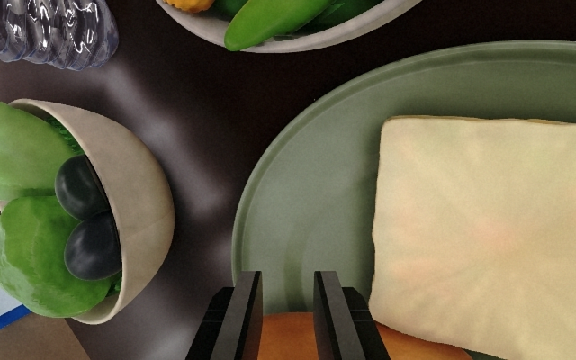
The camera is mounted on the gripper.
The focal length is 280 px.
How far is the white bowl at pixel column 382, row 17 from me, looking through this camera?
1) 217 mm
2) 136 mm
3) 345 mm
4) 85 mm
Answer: 4)
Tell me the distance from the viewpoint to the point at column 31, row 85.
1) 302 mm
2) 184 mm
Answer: 1)
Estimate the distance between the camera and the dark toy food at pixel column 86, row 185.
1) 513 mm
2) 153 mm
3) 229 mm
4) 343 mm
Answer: 2)
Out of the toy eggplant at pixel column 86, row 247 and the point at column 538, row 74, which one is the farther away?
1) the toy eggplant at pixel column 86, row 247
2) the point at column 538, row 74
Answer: 1)
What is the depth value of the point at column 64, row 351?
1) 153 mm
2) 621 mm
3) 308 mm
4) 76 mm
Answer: 2)
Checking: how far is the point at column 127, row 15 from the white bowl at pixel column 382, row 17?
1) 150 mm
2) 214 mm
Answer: 2)
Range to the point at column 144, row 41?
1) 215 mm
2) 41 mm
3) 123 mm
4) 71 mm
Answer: 1)
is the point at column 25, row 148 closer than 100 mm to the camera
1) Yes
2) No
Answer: 2)
